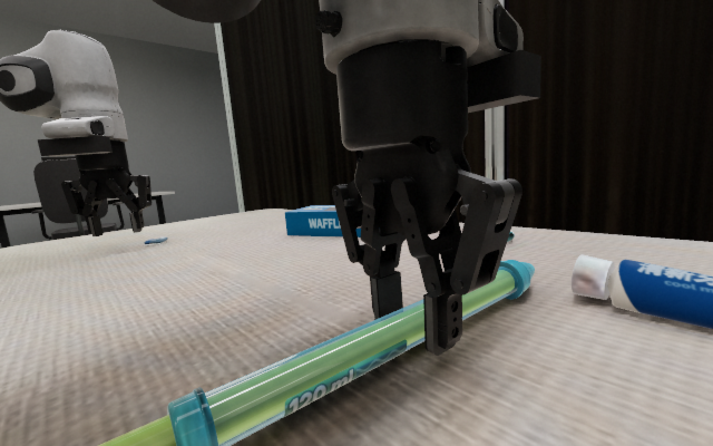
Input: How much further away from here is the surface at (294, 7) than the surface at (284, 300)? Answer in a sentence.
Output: It's 1012 millimeters farther away.
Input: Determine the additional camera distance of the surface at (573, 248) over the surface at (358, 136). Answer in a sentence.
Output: That's about 248 millimeters.
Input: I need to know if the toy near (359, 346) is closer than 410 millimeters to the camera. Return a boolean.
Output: true
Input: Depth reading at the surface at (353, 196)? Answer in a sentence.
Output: The surface at (353, 196) sits about 246 millimeters away.
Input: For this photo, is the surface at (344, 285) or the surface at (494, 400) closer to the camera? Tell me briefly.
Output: Should be the surface at (494, 400).
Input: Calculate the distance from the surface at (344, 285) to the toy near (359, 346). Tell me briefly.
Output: Approximately 168 millimeters.
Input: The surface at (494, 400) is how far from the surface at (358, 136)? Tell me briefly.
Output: Best guess: 153 millimeters.
